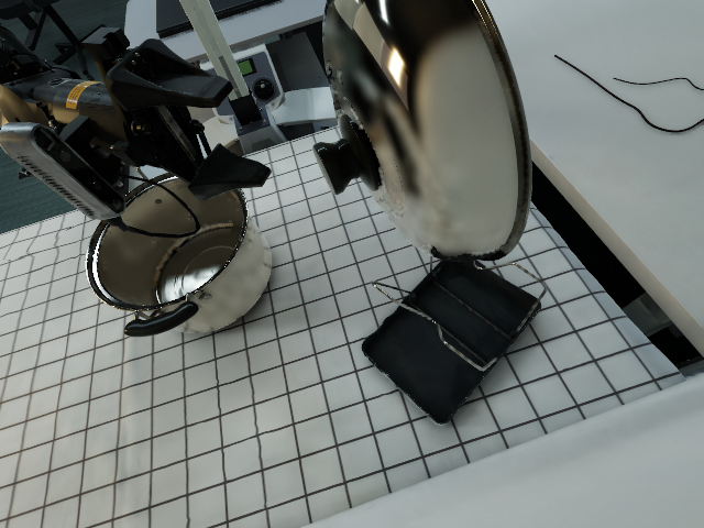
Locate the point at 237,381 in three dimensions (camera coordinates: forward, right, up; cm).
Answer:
(48.6, -15.9, -16.2)

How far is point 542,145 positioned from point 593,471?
0.606m

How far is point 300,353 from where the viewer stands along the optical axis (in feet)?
1.612

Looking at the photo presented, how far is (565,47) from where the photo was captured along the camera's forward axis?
2.369 ft

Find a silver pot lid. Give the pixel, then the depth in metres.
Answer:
[453, 182], 0.170 metres

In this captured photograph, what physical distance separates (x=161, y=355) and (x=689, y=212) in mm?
800

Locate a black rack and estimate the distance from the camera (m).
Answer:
(433, 316), 0.486 m

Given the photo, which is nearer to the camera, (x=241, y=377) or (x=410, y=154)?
(x=410, y=154)

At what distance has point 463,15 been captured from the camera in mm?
143

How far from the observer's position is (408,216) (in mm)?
227

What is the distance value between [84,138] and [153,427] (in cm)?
37.8

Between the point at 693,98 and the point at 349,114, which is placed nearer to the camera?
the point at 349,114

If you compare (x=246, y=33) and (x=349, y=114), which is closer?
(x=349, y=114)

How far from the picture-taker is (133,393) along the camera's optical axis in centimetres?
49.8

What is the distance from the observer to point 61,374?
531 mm

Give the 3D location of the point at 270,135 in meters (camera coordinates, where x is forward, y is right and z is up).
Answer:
(0.757, -0.177, 0.276)

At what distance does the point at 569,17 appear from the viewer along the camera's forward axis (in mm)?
770

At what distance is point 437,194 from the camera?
7.11 inches

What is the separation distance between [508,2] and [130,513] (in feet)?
3.902
